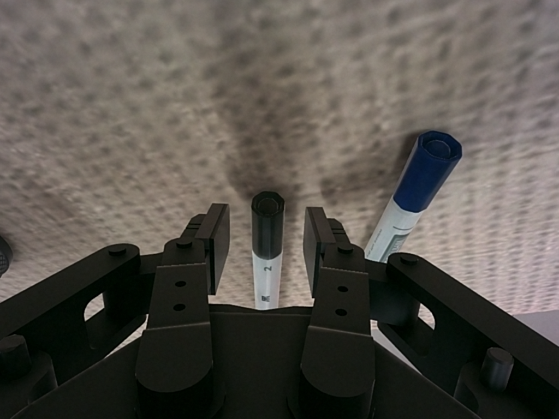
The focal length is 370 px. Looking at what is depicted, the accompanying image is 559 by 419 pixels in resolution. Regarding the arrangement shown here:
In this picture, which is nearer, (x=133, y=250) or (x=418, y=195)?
(x=133, y=250)

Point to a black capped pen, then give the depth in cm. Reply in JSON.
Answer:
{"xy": [262, 286], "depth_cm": 20.7}

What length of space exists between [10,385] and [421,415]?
77mm

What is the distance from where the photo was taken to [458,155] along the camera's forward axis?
127 millimetres

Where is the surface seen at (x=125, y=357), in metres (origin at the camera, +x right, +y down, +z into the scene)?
(-0.030, 0.029, 0.071)

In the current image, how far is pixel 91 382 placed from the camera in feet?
0.215

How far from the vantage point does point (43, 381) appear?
7.5 cm

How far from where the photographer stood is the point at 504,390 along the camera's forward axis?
76mm

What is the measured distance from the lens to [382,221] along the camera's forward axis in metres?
0.166

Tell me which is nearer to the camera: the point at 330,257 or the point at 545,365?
the point at 545,365

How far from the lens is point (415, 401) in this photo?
6.5 cm

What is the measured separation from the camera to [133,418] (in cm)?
5.9

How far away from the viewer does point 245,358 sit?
73 mm

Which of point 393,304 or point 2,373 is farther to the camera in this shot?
point 393,304

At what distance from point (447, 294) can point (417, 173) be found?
0.053 m

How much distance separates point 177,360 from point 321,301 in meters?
0.033

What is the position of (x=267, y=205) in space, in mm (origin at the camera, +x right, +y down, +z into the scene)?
(-5, -2, 159)

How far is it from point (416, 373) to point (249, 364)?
3.2cm
